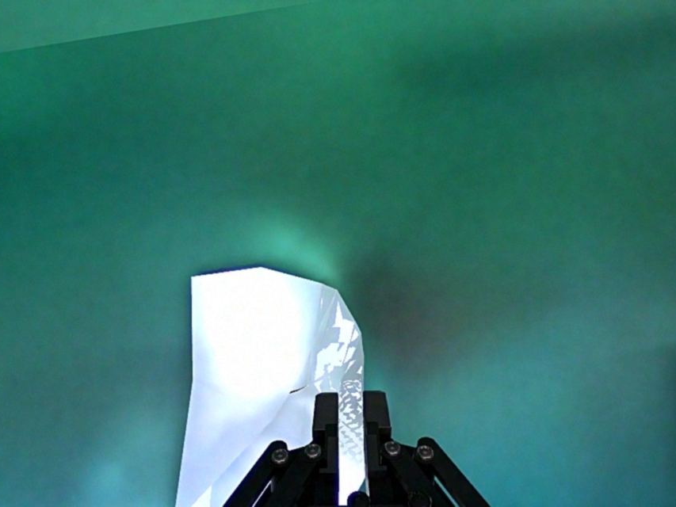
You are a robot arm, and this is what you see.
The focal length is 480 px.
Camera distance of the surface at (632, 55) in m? 0.239 metres
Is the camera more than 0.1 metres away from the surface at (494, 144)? yes
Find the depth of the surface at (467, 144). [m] 0.235 metres
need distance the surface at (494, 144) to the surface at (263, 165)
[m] 0.115 metres
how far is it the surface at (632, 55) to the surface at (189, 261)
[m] 0.244 metres
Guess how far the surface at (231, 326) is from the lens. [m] 0.224 metres
